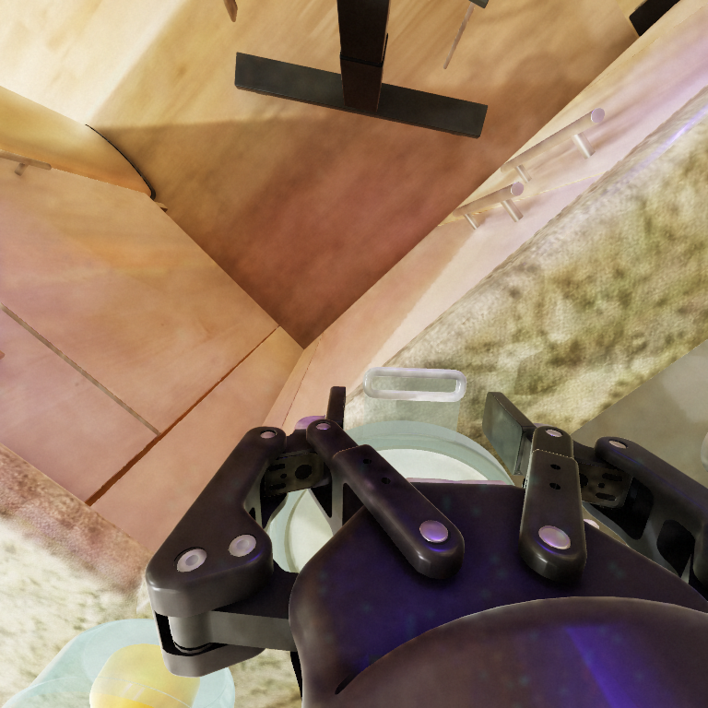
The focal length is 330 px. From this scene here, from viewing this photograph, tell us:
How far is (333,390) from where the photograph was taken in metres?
0.155

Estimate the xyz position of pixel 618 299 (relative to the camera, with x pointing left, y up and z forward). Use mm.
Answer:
(-130, 27, 165)

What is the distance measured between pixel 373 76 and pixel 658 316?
2.320ft

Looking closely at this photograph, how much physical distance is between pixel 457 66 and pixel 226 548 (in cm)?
112.1

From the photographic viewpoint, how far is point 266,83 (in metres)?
0.790

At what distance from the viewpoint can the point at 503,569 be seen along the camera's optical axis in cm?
6.9

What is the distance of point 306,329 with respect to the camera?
1044mm

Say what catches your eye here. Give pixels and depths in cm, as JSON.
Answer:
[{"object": "cabinet door", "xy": [156, 349], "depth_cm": 46.7}]

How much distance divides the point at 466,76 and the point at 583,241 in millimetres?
961

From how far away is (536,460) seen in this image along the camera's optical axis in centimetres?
9.5

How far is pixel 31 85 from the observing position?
0.864m

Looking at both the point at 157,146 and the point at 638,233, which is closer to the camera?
the point at 638,233

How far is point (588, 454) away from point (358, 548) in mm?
92

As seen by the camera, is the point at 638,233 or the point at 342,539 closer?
the point at 342,539

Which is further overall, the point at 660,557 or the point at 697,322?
the point at 697,322

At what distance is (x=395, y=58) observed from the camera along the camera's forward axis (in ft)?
2.742

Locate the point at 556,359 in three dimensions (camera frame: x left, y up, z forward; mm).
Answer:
(-106, -3, 174)

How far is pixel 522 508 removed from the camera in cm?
8.6
